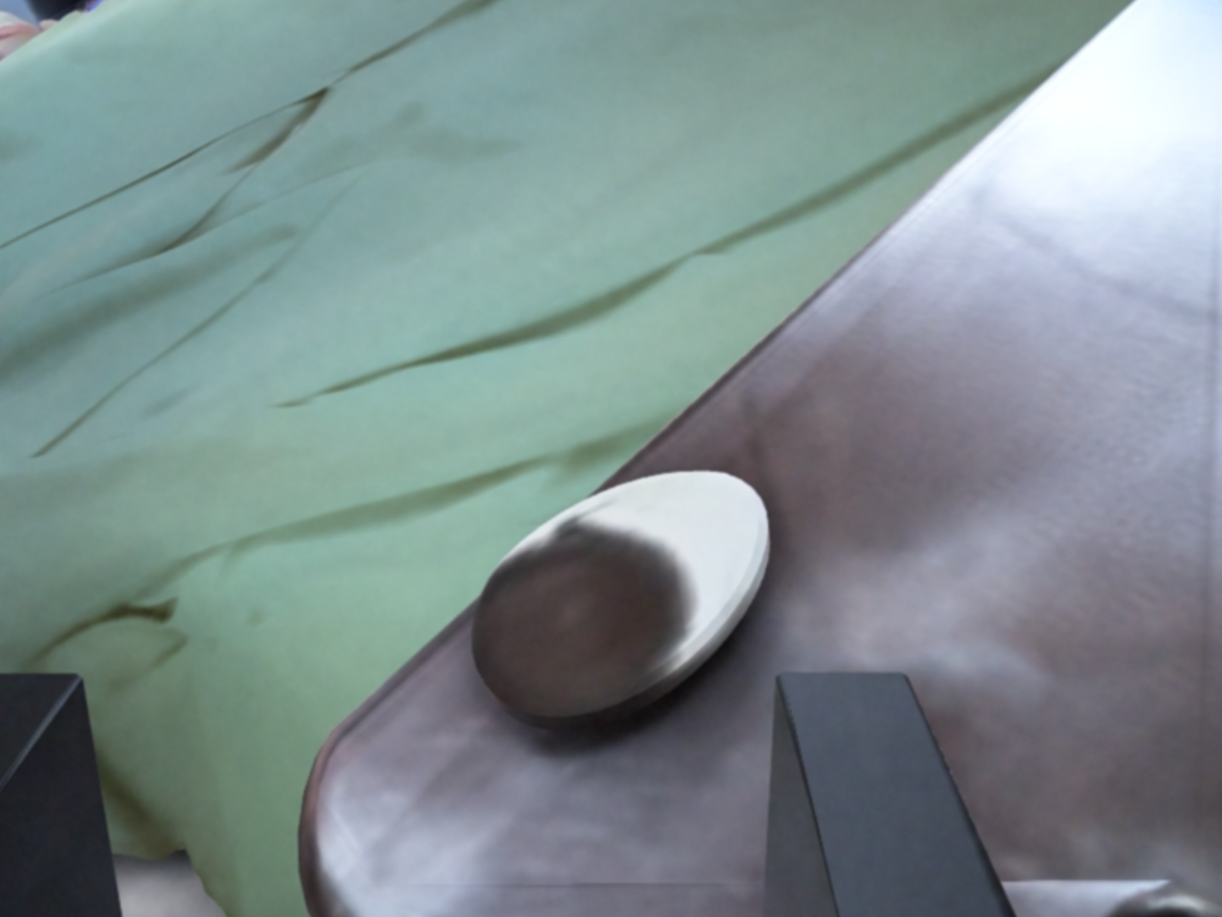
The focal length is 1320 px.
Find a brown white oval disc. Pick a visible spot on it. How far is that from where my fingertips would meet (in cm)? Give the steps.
Where the fingertips would meet: at (432, 843), depth ≈ 7.4 cm
Brown white oval disc: at (626, 603), depth ≈ 13.7 cm
Forward = object depth − fingertip depth = 13.7 − 7.4 = 6.3 cm
Right of the fingertips ≈ 1.2 cm
Down from the fingertips ≈ -0.5 cm
Straight-line distance = √(forward² + right² + down²) = √(6.3² + 1.2² + (-0.5)²) = 6.4 cm
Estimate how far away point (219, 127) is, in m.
0.530
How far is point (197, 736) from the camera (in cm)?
26.4
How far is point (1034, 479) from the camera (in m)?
0.144
